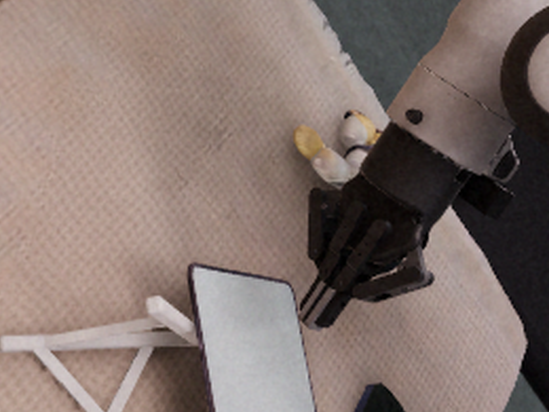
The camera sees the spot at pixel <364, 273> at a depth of 93.4 cm.
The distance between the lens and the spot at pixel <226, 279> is 103.4 cm.
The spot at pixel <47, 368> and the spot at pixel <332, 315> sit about 22.9 cm from each other.
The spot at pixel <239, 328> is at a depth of 103.3 cm.
